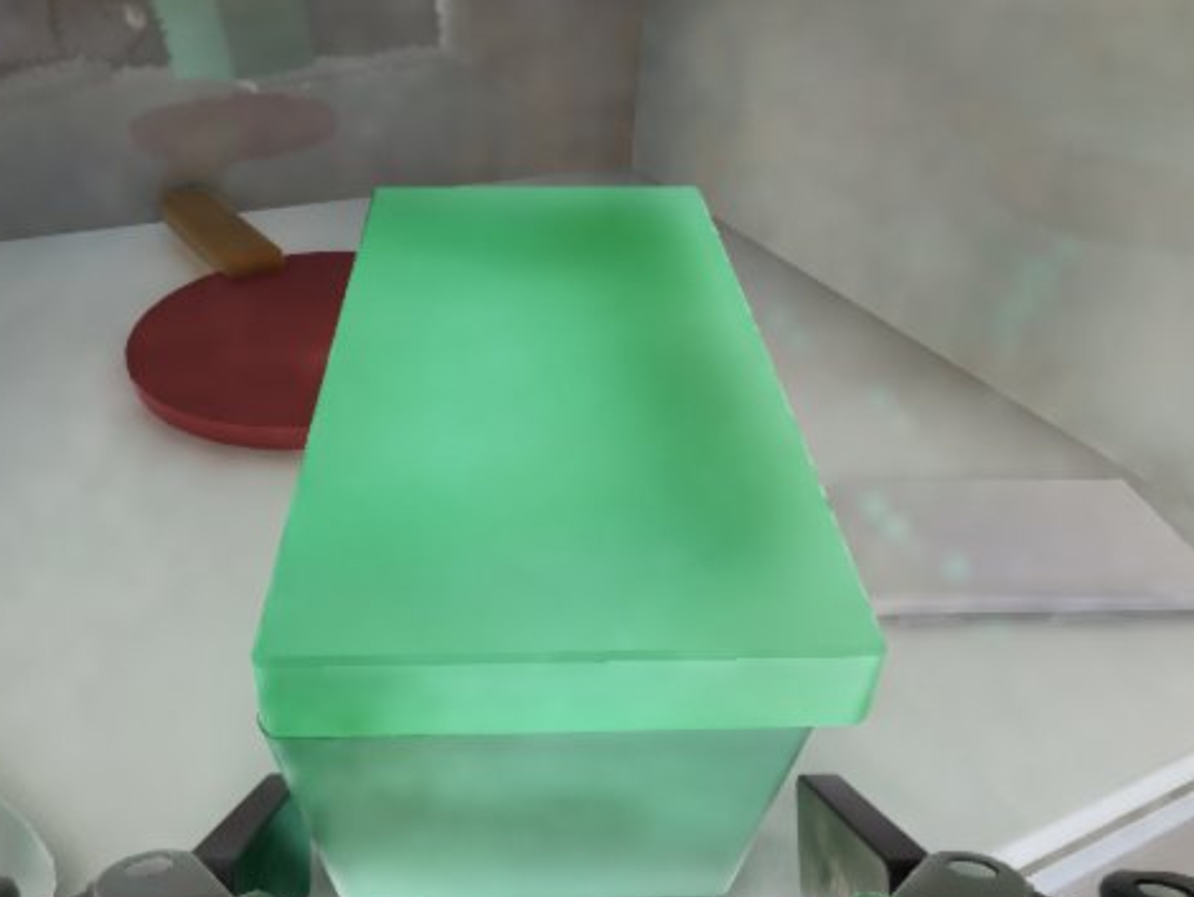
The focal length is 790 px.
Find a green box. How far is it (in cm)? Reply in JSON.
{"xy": [468, 588], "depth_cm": 10.6}
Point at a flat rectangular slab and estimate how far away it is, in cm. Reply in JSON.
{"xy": [1037, 524], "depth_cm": 23.4}
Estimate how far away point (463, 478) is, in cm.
12.1
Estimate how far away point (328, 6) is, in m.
0.42
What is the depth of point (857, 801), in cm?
12.4
